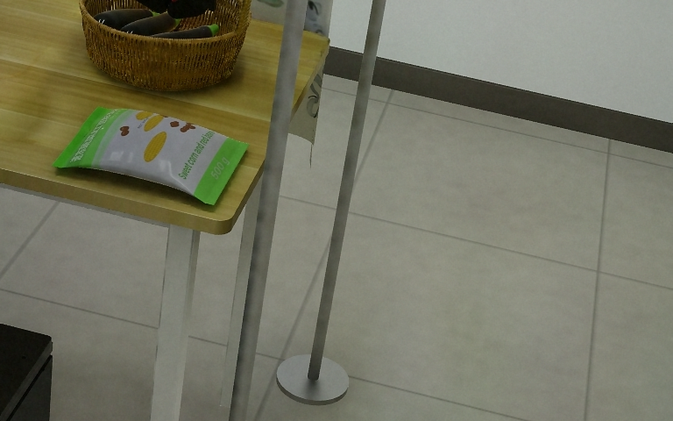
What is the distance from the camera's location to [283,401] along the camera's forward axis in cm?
264.0

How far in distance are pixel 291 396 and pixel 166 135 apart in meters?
0.94

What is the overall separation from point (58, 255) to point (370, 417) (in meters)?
0.77

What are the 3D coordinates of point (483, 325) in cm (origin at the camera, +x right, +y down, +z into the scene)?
(30.8, 24.1, 294.7)

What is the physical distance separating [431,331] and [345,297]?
198 mm

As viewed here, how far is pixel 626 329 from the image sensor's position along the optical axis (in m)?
3.02

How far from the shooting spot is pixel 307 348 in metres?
2.79

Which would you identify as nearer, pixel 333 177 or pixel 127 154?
pixel 127 154

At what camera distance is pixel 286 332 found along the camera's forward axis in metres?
2.82

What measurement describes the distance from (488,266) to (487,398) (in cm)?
47.8

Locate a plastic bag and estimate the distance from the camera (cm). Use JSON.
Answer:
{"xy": [123, 150], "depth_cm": 179.2}

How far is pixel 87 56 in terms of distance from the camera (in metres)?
2.09

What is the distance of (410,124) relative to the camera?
12.085 feet

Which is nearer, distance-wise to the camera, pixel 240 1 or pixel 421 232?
pixel 240 1

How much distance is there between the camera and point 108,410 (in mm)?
2543

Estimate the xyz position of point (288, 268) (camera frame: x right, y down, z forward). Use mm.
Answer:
(-103, 125, 3021)

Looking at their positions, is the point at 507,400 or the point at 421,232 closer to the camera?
the point at 507,400

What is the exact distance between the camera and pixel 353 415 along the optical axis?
103.75 inches
